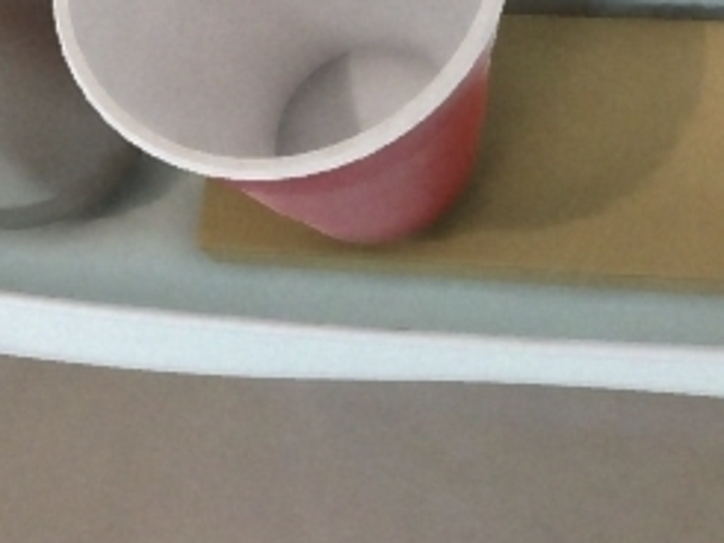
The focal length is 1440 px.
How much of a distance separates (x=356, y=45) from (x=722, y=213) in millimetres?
108

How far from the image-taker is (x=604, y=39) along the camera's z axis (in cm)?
38.8

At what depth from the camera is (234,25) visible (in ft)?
1.181

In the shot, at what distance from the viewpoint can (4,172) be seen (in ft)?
1.190

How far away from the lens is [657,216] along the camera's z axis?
1.221ft

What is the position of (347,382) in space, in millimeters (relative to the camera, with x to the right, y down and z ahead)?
(-9, 67, 887)

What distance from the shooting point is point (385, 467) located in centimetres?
86.9

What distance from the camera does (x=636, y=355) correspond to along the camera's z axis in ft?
1.111

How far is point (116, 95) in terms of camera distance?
287 millimetres

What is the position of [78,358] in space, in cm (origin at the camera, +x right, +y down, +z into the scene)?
(-10.8, 3.3, 54.7)

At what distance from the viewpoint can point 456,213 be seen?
38.3cm

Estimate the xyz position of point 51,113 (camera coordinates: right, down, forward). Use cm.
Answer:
(-7.7, -3.9, 35.4)

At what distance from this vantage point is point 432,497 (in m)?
0.859
